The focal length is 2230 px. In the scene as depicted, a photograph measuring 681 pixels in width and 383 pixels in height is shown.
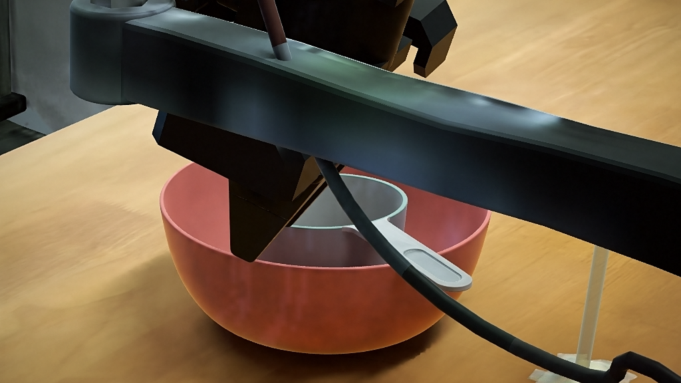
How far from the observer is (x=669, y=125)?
56.58 inches

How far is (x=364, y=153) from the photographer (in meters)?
0.597

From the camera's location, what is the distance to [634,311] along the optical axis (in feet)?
3.879

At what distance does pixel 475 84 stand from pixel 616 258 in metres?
0.282

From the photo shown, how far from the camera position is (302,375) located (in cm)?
110.4

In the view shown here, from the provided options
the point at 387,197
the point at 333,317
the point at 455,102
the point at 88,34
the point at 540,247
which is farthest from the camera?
the point at 540,247

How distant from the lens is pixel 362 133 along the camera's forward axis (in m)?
0.595

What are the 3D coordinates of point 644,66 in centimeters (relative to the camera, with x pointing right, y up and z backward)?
(21.0, 8.6, -153.9)

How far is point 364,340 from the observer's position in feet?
3.602

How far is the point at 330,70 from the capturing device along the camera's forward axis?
0.608m

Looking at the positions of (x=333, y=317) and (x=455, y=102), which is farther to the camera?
(x=333, y=317)

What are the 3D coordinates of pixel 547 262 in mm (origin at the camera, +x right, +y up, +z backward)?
(115, -40, -1236)

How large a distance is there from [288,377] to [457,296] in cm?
9.7

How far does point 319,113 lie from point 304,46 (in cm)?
2.9

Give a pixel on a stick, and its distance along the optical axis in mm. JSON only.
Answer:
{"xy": [590, 305], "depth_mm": 1087}

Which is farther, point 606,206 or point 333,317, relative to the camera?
point 333,317

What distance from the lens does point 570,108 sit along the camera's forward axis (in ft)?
4.793

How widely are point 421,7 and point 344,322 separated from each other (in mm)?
186
